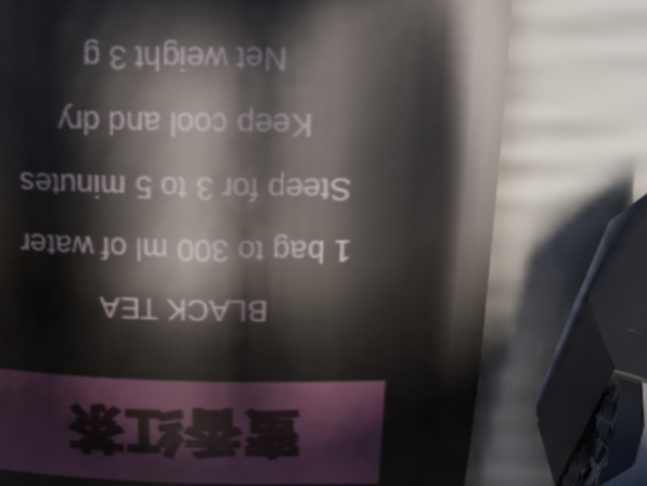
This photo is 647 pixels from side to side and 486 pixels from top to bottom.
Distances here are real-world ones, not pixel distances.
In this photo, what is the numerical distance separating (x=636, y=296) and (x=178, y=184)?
0.055m

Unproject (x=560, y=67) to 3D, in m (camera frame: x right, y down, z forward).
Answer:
(0.030, -0.022, 0.135)

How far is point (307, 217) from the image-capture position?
0.131m

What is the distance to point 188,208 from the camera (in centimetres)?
12.9

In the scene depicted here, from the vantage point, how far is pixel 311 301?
0.439 feet

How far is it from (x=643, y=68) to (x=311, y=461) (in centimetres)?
6.7

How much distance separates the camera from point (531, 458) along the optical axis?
14.9cm

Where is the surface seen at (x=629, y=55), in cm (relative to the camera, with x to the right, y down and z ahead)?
(3.8, -2.4, 13.5)

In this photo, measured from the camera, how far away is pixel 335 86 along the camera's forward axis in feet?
0.419

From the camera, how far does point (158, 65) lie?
12.6cm

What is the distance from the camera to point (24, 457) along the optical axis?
0.140m

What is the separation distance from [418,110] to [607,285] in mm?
32

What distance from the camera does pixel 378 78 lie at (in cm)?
12.8

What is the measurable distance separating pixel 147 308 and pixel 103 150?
0.021 metres
